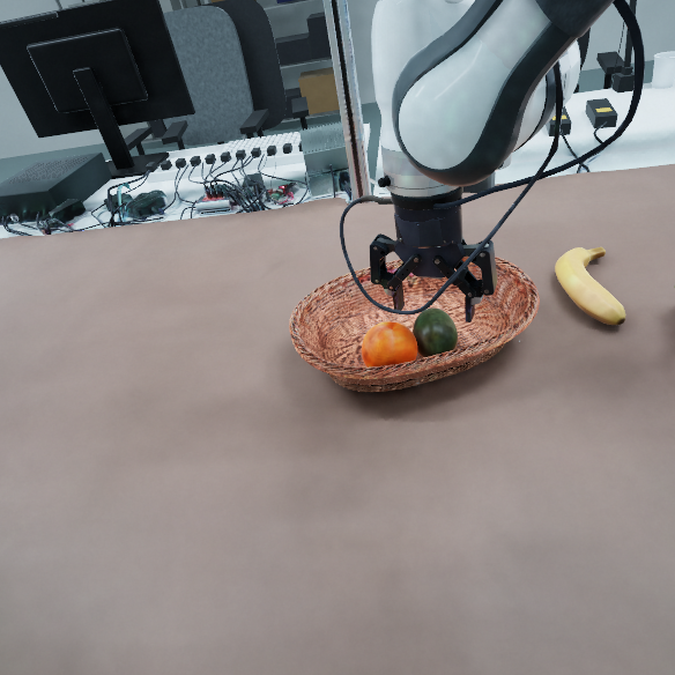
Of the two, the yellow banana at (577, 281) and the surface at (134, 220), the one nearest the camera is the yellow banana at (577, 281).
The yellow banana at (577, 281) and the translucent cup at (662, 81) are 1147 millimetres apart.
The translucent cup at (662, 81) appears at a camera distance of 1419 millimetres.
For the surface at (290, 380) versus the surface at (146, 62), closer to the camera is the surface at (290, 380).
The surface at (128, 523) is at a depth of 563 millimetres.
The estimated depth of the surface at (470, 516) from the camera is 500 millimetres.
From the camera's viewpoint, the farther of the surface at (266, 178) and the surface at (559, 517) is the surface at (266, 178).
